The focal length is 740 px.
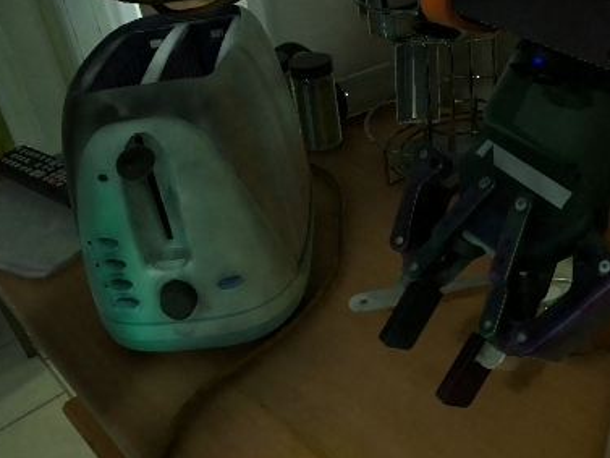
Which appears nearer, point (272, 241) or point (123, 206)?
point (123, 206)

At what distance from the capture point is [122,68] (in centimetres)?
59.0

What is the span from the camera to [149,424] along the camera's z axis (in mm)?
476

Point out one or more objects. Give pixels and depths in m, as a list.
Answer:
- wire spice rack carousel [453, 143]: 0.662 m
- silver toaster [211, 222]: 0.469 m

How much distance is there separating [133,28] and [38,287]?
0.761 feet

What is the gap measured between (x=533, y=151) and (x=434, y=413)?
0.184 m

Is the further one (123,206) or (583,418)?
(123,206)

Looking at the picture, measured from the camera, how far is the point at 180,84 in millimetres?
459

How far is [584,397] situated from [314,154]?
402 mm

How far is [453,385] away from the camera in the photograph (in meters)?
0.351

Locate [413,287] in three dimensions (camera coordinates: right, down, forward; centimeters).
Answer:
(5.6, 3.0, 38.4)

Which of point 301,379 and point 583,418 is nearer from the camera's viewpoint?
point 583,418

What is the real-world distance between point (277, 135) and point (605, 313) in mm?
271

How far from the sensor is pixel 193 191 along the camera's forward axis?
1.507 feet

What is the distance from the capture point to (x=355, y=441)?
440 millimetres

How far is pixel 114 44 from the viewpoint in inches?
22.34

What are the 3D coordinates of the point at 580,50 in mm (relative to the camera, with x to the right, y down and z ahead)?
(89, -57, 242)

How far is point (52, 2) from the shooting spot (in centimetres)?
164.1
